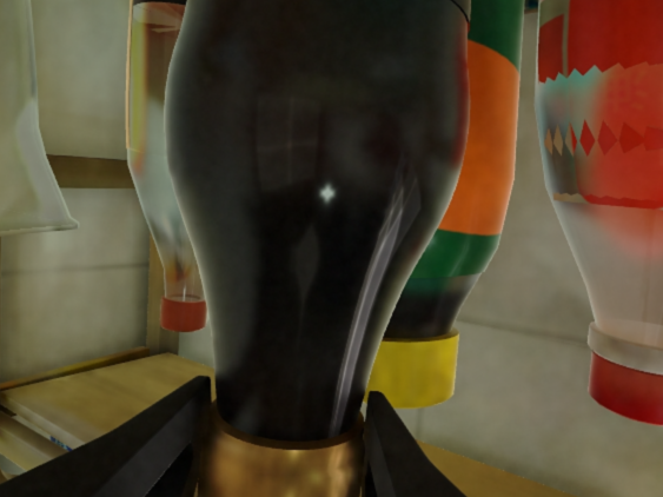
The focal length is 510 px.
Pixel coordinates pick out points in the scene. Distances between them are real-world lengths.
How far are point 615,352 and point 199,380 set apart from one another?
0.13 meters

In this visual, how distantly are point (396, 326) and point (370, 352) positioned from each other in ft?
0.31

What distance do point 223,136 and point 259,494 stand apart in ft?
0.22

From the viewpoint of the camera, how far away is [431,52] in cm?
8.4

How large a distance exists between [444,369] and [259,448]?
0.379ft

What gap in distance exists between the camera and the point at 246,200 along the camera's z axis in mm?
84

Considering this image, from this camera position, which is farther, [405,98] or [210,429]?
[210,429]

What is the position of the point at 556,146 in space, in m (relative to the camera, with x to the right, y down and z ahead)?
(0.070, -0.032, 0.160)

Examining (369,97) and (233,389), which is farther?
(233,389)

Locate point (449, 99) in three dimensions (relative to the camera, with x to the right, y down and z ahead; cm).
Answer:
(2.0, -2.5, 8.7)

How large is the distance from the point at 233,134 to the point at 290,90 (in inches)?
0.45

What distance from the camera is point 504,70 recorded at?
17.3 cm

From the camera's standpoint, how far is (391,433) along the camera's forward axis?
3.60 inches

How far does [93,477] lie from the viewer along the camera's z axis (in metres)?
0.07

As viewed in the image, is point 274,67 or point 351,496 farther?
point 351,496

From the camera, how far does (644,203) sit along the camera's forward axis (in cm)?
14.0

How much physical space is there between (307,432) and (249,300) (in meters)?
0.03

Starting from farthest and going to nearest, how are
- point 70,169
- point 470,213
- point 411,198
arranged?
point 70,169, point 470,213, point 411,198

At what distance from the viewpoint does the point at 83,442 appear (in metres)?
0.26

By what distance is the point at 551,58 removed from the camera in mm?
155

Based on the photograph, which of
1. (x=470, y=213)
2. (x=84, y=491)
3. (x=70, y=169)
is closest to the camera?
(x=84, y=491)

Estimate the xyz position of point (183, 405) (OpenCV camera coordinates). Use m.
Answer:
(-0.028, 0.030, 0.097)

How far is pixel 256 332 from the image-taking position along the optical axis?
0.09 meters
